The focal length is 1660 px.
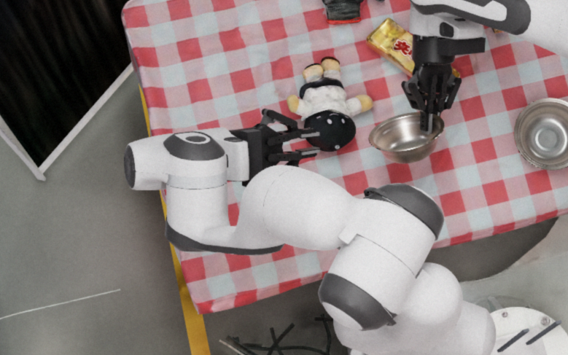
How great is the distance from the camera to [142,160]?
8.474 ft

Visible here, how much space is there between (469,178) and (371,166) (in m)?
0.179

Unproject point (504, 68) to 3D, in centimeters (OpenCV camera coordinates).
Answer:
(40.7, -20.0, 305.0)

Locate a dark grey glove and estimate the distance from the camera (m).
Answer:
(338, 9), 3.061 m

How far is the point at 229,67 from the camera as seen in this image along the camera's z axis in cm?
305.7

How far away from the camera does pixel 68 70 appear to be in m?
3.326

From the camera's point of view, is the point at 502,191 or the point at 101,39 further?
the point at 101,39

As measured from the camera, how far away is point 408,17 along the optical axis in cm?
307.1

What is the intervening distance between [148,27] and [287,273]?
52.8 centimetres

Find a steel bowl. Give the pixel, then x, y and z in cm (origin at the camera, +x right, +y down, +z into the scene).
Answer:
(394, 132), at (19.5, -7.9, 290.6)

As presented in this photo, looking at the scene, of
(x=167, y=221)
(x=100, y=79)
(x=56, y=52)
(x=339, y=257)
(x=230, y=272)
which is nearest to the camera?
(x=339, y=257)

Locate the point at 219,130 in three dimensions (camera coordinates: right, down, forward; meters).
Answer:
(-0.104, -0.075, 2.675)

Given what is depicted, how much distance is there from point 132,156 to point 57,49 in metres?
0.657

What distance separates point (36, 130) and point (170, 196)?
36.63 inches

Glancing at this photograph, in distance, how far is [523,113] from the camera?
9.802 feet

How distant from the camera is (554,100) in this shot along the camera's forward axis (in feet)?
9.814

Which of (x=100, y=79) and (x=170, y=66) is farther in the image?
(x=100, y=79)

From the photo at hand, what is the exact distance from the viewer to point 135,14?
3.078m

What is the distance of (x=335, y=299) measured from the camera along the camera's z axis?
89.22 inches
